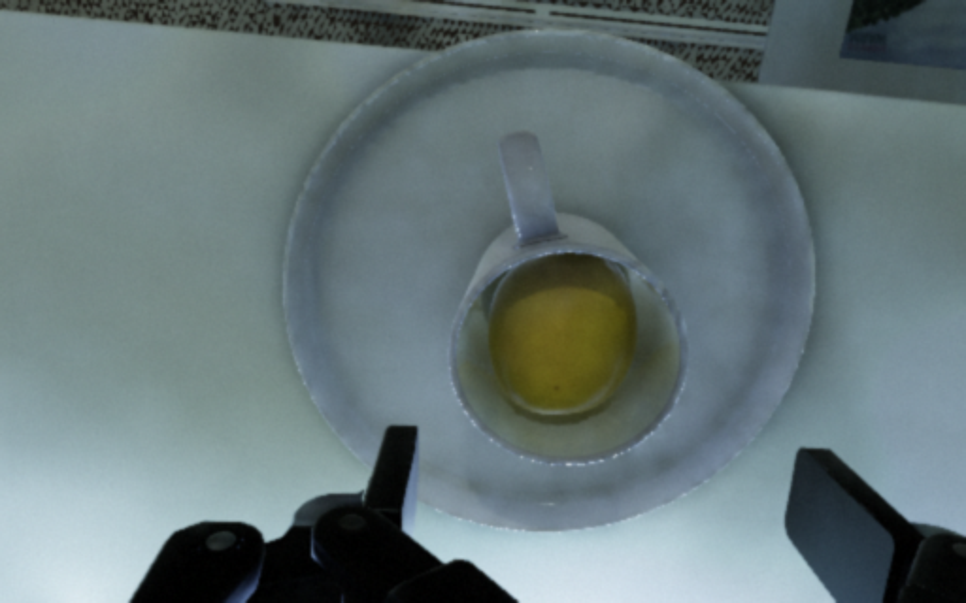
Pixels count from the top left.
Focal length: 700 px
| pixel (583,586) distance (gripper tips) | 29.9 cm |
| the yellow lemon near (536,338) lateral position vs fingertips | left: 0.6 cm |
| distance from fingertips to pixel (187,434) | 31.3 cm |
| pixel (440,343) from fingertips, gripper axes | left: 5.1 cm, down: 4.0 cm, forward: 20.3 cm |
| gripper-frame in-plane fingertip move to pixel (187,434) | left: 19.9 cm, down: 10.1 cm |
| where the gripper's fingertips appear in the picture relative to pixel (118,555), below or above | above |
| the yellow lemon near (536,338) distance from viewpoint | 27.6 cm |
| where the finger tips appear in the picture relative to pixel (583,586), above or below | above |
